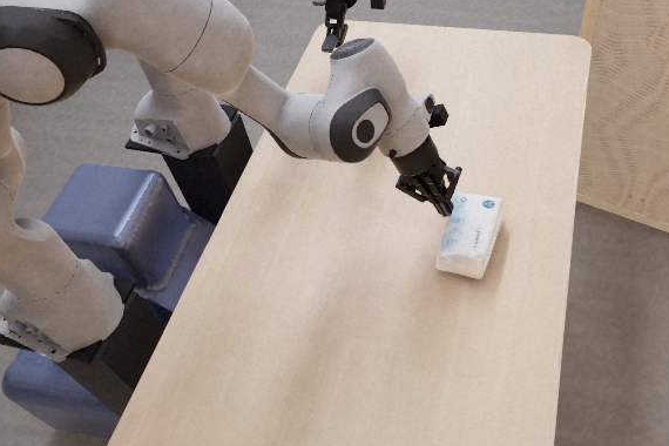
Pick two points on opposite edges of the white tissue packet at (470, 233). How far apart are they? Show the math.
Physical size ~ 15.2 cm
Edges: (460, 274), (481, 196)
Size in pixels = sqrt((481 - 460)**2 + (274 - 196)**2) = 81 px
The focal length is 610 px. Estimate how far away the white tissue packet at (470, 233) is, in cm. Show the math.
Distance = focal length * physical size / size in pixels = 610 * 15.2 / 81 = 114.5 cm
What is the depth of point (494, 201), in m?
1.12
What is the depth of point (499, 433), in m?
0.95
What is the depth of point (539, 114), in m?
1.34
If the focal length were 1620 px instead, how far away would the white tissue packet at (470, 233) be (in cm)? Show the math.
Distance = focal length * physical size / size in pixels = 1620 * 15.2 / 81 = 304.0 cm
